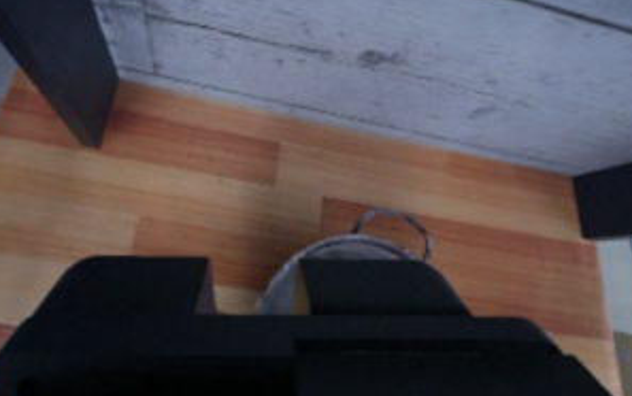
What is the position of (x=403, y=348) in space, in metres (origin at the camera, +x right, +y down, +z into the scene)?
(0.008, 0.016, 0.039)

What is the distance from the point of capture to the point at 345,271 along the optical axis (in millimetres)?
48

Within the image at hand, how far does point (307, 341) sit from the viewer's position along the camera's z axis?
0.04 m

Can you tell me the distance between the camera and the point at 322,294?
0.04m

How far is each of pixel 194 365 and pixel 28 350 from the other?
0.054 ft

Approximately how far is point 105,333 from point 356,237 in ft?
0.43

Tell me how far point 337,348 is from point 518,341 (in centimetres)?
1.9

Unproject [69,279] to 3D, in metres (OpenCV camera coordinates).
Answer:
(-0.032, 0.012, 0.039)

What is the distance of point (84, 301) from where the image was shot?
3.7cm

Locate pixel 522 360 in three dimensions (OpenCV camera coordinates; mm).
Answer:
(19, 17, 41)

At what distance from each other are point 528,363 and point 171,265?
41 millimetres

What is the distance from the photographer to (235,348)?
3.4cm

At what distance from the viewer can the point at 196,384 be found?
37 mm

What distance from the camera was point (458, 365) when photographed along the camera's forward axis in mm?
39

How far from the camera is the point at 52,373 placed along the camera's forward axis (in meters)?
0.03

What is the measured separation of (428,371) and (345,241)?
12.2 centimetres

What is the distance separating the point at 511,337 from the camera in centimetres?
4.1
